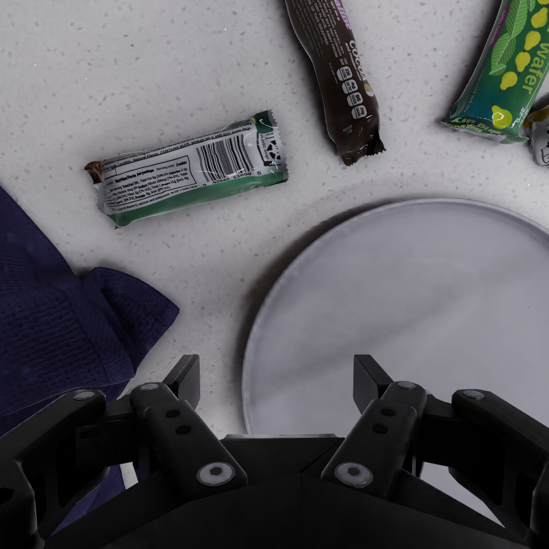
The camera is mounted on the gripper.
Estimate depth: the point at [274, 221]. 10.0 inches
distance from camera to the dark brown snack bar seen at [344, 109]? 8.7 inches
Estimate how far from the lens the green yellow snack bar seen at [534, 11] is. 8.7 inches
